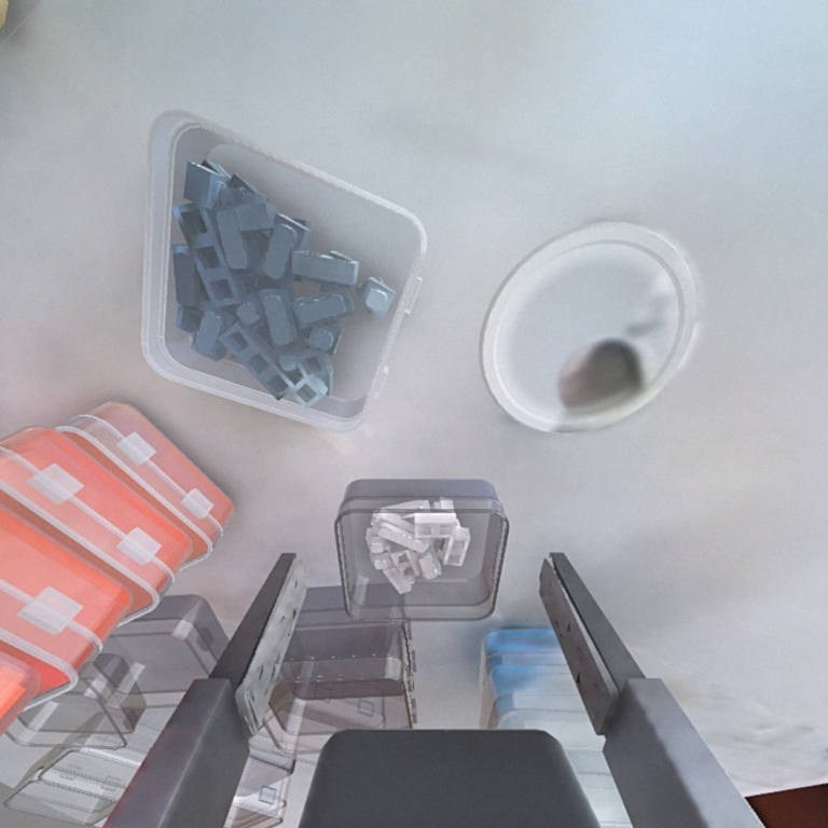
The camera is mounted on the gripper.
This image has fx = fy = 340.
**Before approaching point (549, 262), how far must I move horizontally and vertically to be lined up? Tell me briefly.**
Shift it 32 mm right and 92 mm up.

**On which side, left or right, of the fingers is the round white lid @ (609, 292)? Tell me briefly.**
The answer is right.

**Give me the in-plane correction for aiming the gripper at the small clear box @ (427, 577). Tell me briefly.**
Move 2 mm right and 7 mm down to align with the small clear box @ (427, 577).

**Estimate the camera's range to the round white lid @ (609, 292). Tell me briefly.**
Its depth is about 92 mm.

